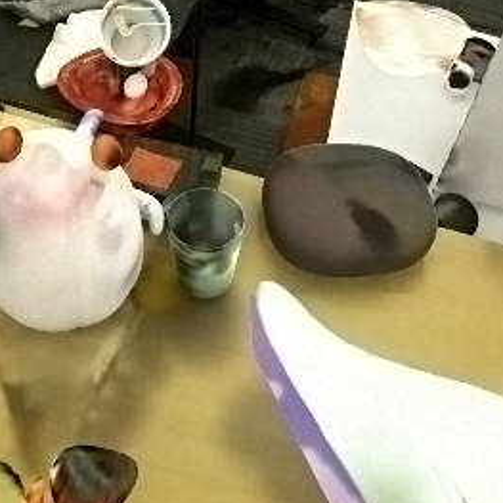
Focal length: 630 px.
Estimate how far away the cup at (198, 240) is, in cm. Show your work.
Real size ≈ 7.1 cm
Edge pixels: (168, 233), (238, 251)
Size in pixels = √((238 − 168)² + (251 − 233)²) = 72 px
Depth = focal length × real size ÷ size in pixels = 630 × 7.1 ÷ 72 = 62.1 cm
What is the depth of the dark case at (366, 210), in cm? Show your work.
Real size ≈ 19.9 cm
Edge pixels: (263, 210), (435, 210)
Size in pixels = 435 − 263 = 172 px
Depth = focal length × real size ÷ size in pixels = 630 × 19.9 ÷ 172 = 72.9 cm
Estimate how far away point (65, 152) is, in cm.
49.5
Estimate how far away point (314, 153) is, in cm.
74.1
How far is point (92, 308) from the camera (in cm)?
54.0
